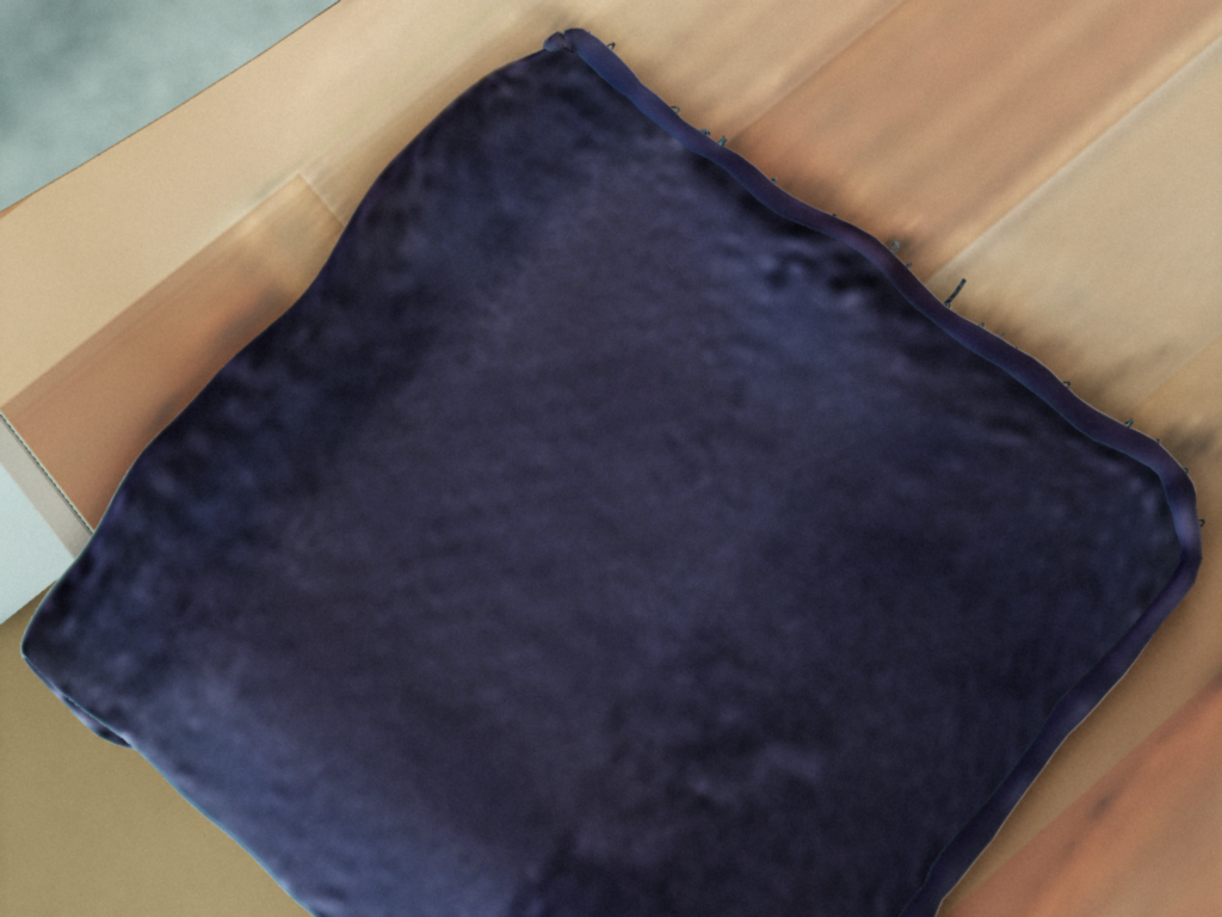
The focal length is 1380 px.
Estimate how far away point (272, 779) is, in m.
0.160
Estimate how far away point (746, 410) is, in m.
0.167
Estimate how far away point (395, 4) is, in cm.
18.3
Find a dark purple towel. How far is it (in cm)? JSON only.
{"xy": [411, 588], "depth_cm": 16.4}
